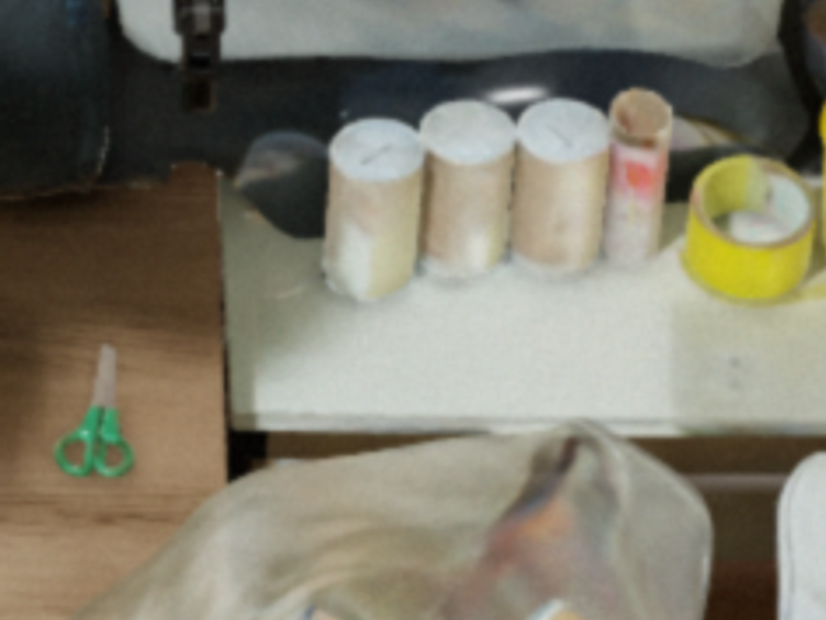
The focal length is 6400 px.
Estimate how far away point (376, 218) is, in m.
4.387
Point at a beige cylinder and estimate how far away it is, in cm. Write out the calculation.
Location: (365, 197)
Endpoints: (368, 300), (379, 119)
Span in pixels = √((379 - 368)² + (300 - 119)²) = 181 px
Physical span ≈ 12.7 cm
Distance = focal length × physical span / span in pixels = 6400 × 12.7 / 181 = 449.1 cm
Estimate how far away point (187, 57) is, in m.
4.167
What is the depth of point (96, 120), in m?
4.386
